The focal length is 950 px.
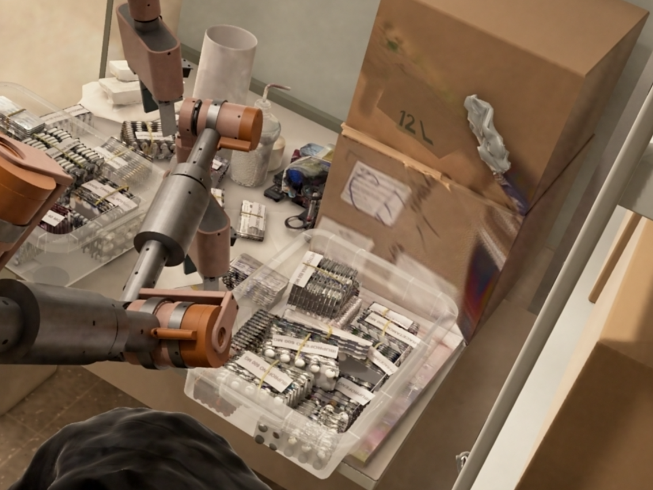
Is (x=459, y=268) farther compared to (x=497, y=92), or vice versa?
(x=459, y=268)

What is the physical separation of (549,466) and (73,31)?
1.447 m

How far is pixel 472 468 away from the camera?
0.218 meters

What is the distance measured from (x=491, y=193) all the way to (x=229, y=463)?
533 mm

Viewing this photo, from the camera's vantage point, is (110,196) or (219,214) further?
(110,196)

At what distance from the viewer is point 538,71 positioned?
1.228 metres

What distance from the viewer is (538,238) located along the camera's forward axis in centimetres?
161.2

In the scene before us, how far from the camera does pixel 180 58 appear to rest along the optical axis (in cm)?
131.5

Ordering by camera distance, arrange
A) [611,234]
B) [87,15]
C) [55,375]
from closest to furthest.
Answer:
[611,234], [87,15], [55,375]

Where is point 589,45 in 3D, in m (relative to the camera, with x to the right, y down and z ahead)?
(0.359, -0.272, 1.288)

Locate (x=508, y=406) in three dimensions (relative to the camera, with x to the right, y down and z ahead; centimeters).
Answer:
(3.9, 3.5, 20.5)

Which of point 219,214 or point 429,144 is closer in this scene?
point 219,214

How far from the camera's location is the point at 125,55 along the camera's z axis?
4.603 feet

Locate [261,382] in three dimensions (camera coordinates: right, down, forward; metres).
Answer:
(-0.081, 0.171, 1.178)

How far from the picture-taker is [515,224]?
4.372ft

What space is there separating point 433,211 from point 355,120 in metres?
0.179

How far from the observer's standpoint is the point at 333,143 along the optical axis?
1876 mm

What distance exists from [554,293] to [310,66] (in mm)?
1746

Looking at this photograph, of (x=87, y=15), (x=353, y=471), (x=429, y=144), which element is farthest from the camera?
(x=87, y=15)

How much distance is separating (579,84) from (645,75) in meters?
0.208

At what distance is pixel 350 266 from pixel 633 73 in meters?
0.617

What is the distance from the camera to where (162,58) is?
1.292 metres

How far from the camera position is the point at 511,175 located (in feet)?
4.311
